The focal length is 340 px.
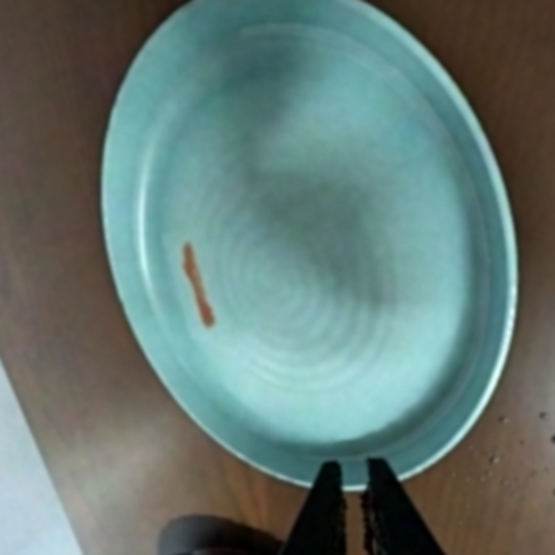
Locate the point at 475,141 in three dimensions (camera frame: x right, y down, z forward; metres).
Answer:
(0.050, -0.030, 0.082)

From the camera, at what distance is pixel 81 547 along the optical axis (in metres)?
0.505

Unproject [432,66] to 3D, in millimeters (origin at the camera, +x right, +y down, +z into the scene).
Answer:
(39, -47, 86)

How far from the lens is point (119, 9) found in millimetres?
180

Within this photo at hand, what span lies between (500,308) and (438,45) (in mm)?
78

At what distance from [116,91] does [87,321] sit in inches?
6.32

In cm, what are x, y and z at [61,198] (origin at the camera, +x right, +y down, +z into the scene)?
(-12.4, -3.8, 25.0)

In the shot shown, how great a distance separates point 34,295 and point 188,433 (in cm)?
17.2

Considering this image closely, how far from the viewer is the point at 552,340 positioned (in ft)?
0.319

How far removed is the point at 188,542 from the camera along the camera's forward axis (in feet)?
0.982

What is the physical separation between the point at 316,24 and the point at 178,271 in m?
0.121

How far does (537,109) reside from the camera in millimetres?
93

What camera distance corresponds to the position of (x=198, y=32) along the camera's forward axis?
13.7 centimetres

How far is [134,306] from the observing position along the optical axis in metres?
0.199

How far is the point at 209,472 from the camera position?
0.243m

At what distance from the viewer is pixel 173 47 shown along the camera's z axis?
14.4cm
